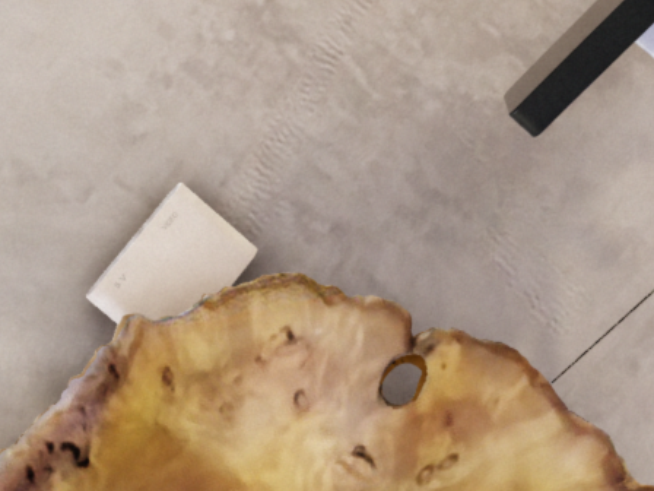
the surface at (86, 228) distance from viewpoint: 31.2 cm
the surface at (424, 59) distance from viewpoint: 34.6 cm
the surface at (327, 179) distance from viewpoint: 33.4 cm
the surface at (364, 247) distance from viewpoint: 33.7 cm
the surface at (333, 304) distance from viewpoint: 27.9 cm
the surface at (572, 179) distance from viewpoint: 35.9 cm
